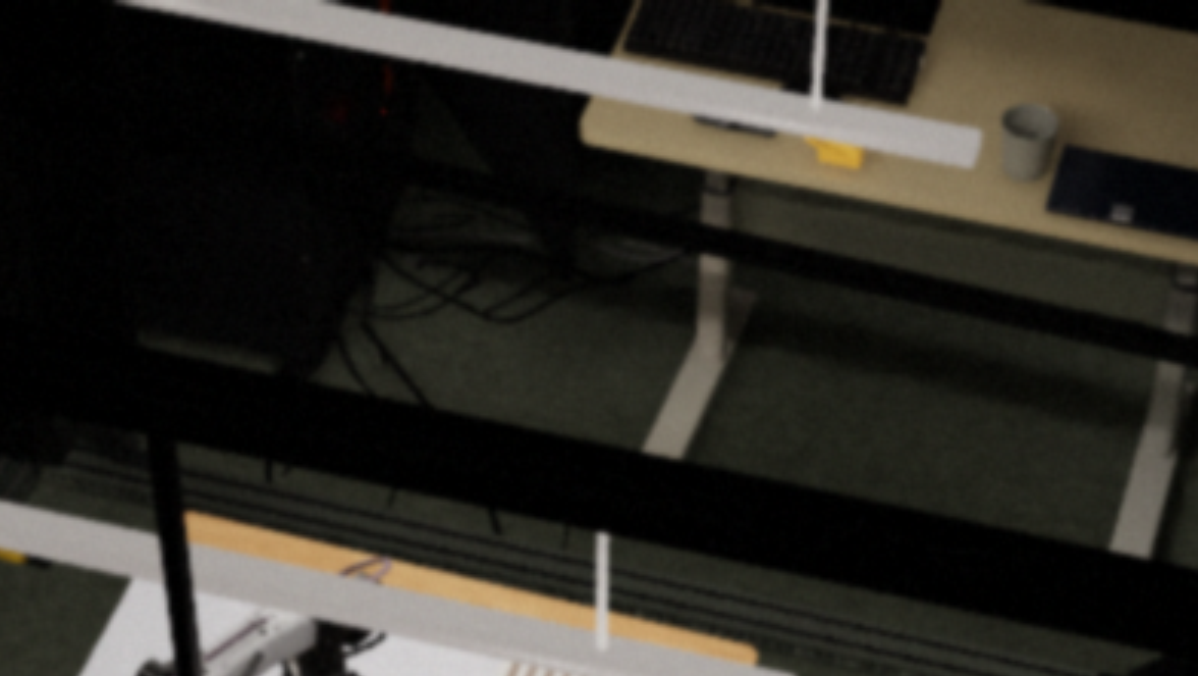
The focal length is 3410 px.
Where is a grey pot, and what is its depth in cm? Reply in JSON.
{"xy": [1025, 133], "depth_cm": 498.8}
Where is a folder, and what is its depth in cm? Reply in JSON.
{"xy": [1150, 203], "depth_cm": 492.8}
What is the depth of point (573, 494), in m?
2.928
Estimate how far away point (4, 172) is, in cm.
513.2
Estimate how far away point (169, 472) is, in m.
3.054
